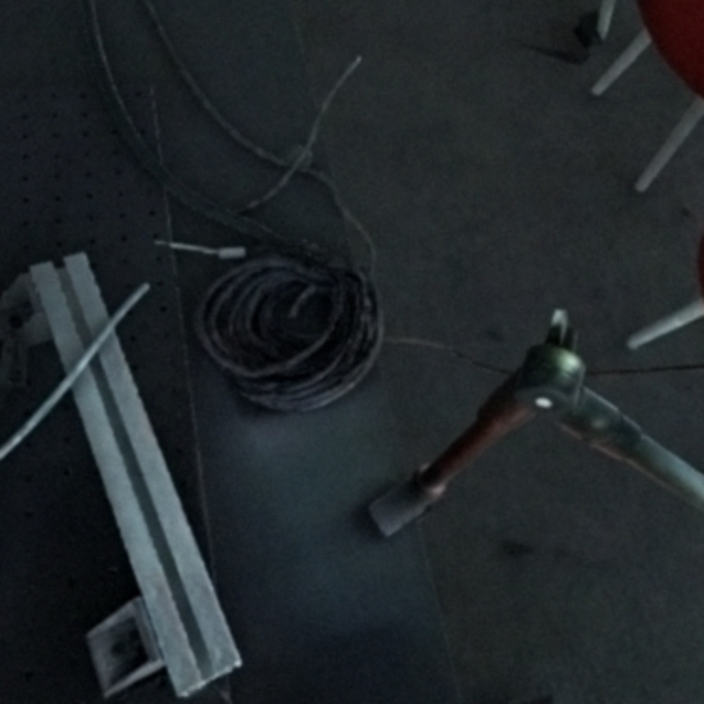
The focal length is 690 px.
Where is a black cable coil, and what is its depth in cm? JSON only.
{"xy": [318, 374], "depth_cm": 55.5}
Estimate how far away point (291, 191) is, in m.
0.690
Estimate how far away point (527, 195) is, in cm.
187.5
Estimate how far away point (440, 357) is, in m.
1.549
